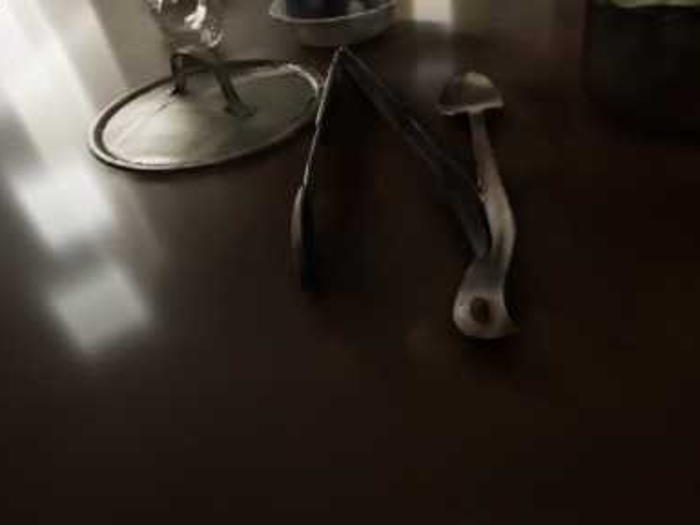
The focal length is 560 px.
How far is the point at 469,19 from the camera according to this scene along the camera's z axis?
555 millimetres

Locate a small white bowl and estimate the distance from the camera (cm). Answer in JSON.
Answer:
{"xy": [319, 28], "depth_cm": 51.9}

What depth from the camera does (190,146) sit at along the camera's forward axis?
16.18 inches

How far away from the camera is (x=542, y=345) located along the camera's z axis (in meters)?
0.231

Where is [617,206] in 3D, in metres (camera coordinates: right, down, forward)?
(0.142, -0.030, 0.294)

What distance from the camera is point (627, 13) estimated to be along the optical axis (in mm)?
316

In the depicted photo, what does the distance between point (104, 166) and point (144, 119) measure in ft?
0.192

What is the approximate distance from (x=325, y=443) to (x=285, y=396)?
0.029 meters

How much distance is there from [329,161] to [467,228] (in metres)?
0.124

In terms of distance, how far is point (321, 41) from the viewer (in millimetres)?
533

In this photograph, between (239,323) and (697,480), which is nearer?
(697,480)

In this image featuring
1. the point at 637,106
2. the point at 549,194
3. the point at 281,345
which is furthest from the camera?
the point at 637,106

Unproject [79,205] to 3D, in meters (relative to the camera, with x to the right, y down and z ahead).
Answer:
(-0.178, -0.038, 0.378)

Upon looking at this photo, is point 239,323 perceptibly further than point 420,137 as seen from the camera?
No

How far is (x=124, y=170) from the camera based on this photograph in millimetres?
402

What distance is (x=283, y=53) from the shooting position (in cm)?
55.1

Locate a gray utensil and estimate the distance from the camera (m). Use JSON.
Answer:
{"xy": [471, 95], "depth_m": 0.414}

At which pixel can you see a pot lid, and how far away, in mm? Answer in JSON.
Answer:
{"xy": [199, 121], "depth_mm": 432}

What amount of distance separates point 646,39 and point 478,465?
0.863 feet

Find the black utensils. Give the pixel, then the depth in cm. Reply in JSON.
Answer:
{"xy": [482, 241], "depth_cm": 27.1}

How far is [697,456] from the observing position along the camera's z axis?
0.607 feet
